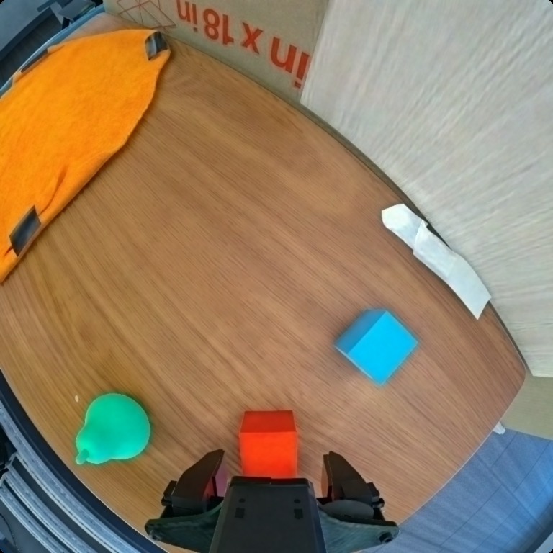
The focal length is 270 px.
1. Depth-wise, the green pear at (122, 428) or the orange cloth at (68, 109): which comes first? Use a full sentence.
Between the green pear at (122, 428) and the orange cloth at (68, 109), the one more in the foreground is the green pear.
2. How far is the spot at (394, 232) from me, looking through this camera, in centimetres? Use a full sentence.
The distance between the lens and the spot at (394, 232) is 16 centimetres.
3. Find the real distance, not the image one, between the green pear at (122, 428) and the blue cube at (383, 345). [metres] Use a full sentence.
In the real scene, the green pear at (122, 428) and the blue cube at (383, 345) are separated by 0.15 metres, point to point.
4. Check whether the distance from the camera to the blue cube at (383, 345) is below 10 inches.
yes
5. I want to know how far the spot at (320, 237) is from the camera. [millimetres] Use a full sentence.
The range from the camera to the spot at (320, 237) is 157 millimetres.
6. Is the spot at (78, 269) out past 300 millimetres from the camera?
no
